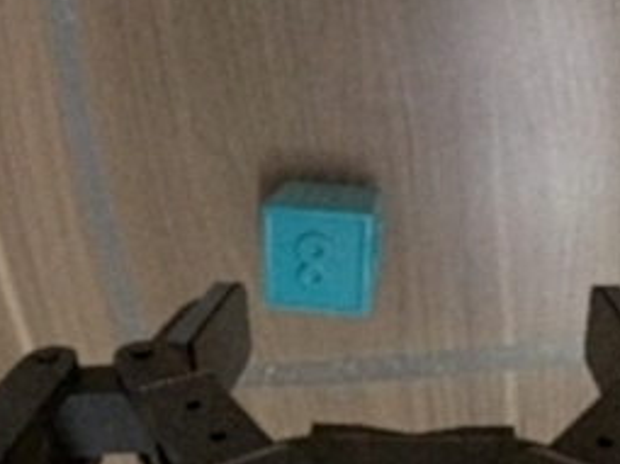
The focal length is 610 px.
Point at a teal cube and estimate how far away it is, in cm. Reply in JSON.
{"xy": [336, 278], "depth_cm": 29.5}
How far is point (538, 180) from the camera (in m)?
0.334
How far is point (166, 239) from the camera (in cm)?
35.3
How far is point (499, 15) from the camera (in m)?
0.313
